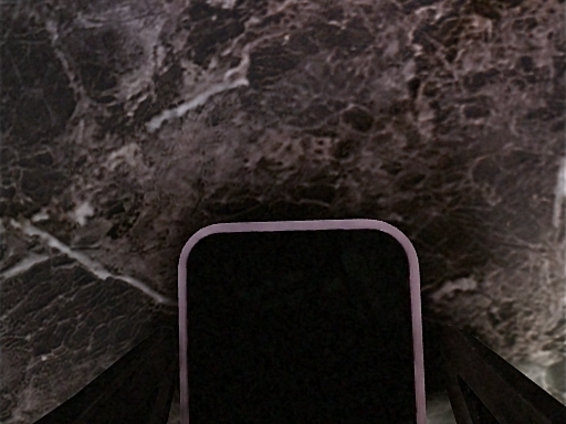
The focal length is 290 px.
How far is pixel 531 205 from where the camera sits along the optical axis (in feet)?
0.315

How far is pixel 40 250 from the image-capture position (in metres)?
0.111

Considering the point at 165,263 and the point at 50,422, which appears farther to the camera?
the point at 165,263

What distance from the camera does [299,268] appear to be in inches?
3.52

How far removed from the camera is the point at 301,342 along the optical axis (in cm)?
8.9

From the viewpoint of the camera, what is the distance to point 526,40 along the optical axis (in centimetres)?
9.7

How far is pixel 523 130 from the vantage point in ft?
0.318

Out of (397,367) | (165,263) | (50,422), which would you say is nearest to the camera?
(50,422)

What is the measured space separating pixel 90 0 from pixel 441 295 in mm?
171

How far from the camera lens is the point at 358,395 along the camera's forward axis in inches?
3.42

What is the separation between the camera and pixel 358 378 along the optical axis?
87 millimetres

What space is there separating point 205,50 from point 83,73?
1.92 inches

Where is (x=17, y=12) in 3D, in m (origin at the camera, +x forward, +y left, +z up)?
(0.114, 0.106, 0.080)

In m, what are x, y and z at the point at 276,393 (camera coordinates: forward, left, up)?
(0.089, 0.002, -0.057)

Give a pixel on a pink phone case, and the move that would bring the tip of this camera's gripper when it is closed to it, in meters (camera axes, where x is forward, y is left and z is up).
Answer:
(419,411), offset (-0.014, -0.033, -0.014)

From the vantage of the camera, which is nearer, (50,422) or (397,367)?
(50,422)

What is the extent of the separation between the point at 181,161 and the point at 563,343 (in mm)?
145

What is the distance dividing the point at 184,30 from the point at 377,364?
0.441 ft
